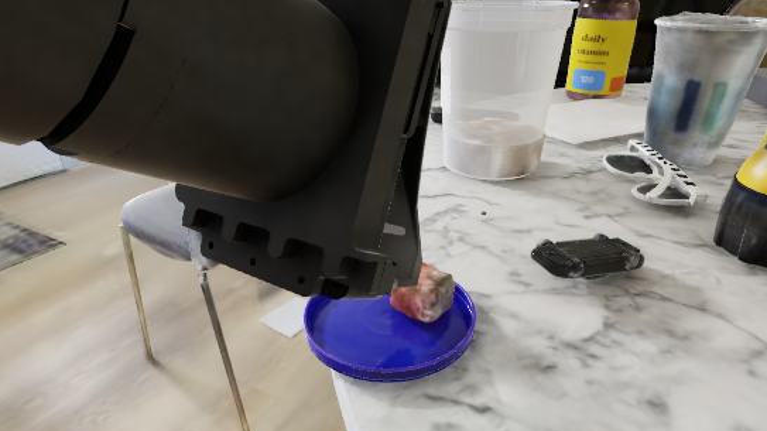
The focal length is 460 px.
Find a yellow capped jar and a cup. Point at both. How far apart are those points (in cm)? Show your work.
Yellow capped jar: at (593, 61), depth ≈ 64.0 cm
Cup: at (718, 81), depth ≈ 38.8 cm
Offset in the image plane ≈ 11.8 cm
Depth offset = 64.0 - 38.8 = 25.2 cm
Distance = √(offset in the image plane² + depth offset²) = √(11.8² + 25.2²) = 27.8 cm
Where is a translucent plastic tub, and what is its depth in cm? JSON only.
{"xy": [507, 67], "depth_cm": 35.3}
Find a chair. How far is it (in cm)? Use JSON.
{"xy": [158, 231], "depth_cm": 94.1}
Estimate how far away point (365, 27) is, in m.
0.117
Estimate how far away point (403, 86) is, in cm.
11.7
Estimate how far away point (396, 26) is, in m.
0.112
